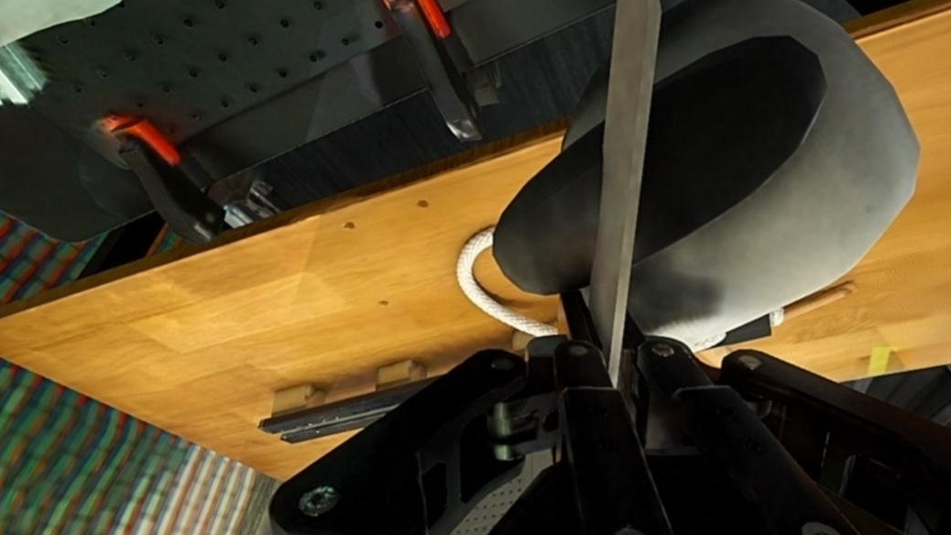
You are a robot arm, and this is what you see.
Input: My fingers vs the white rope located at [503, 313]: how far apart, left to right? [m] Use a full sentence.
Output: Measured sideways from the fingers, the position of the white rope located at [503, 313] is 0.018 metres left.
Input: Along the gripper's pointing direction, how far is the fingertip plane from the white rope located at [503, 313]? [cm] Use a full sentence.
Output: Along the tool axis, the white rope located at [503, 313] sits beyond the tool tip by 39.5 centimetres.
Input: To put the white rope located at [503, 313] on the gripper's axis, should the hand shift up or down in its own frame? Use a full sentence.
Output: In the tool frame, the vertical direction toward the white rope located at [503, 313] is down.
